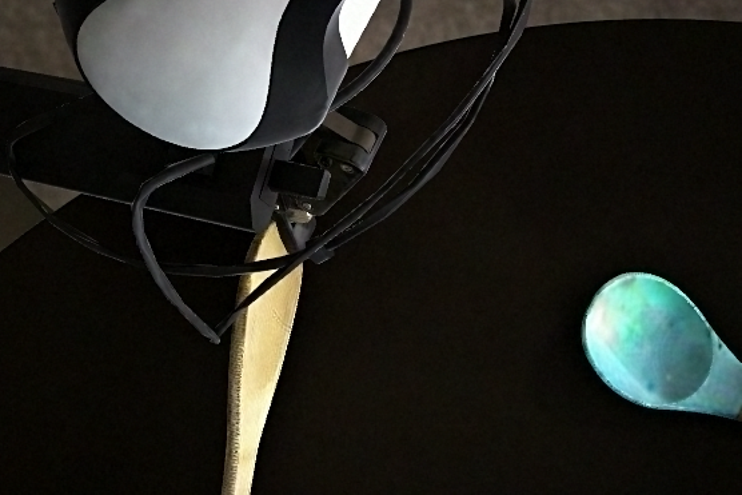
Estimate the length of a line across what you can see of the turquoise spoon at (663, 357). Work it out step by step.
Actual size: about 6.0 cm
Edge pixels: (656, 408), (674, 285)
Size in pixels = sqrt((674 - 656)^2 + (408 - 285)^2) = 124 px
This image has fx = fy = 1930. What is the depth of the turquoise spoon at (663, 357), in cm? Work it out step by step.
Depth = focal length * actual size / size in pixels = 1930 * 6.0 / 124 = 93.4 cm
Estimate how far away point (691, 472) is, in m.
0.948
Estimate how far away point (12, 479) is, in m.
0.935
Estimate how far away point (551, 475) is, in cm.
94.5
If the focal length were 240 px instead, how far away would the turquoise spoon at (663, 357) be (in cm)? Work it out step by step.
Depth = focal length * actual size / size in pixels = 240 * 6.0 / 124 = 11.6 cm
